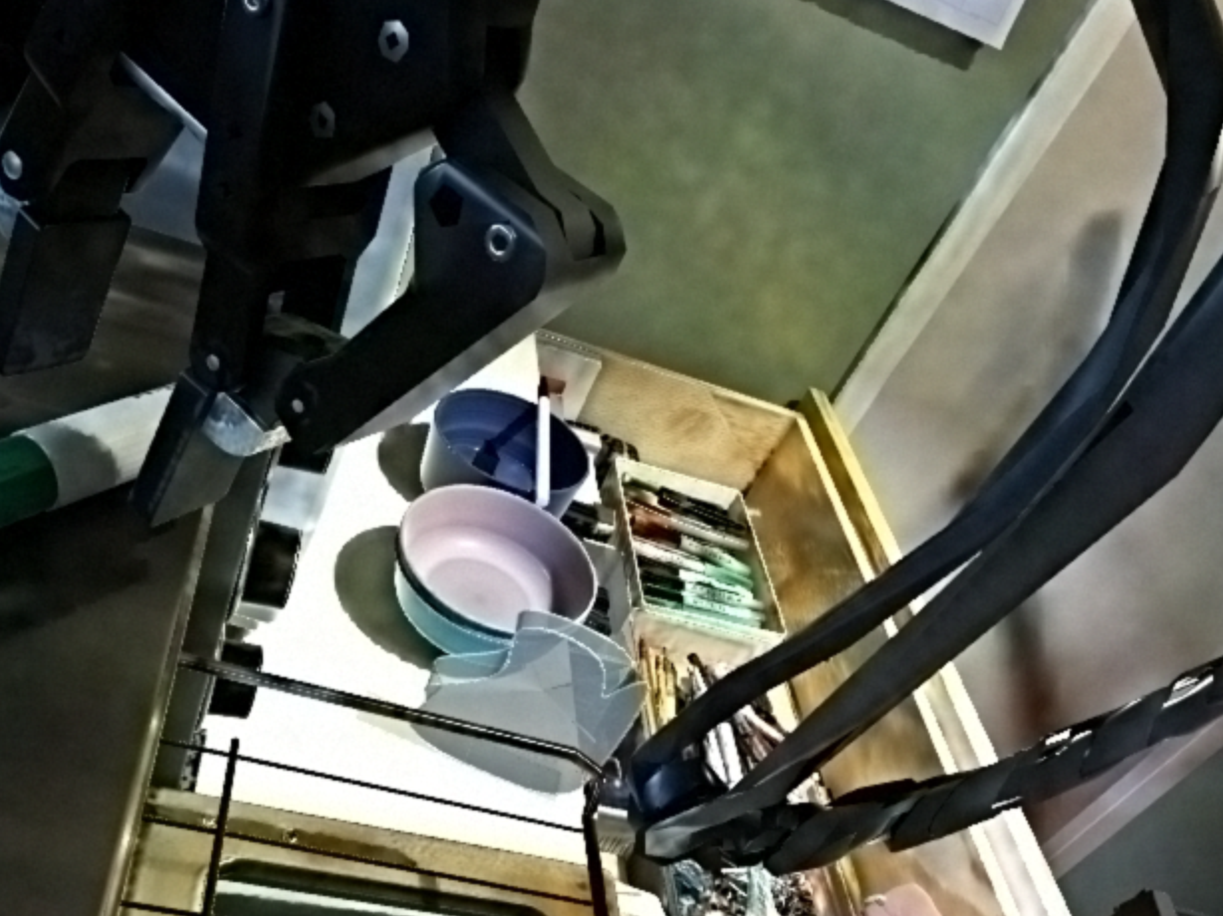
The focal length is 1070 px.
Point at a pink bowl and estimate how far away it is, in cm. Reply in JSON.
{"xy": [483, 538], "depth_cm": 65.3}
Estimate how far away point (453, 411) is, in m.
0.72
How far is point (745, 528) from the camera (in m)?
1.12
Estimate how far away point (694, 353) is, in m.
1.17
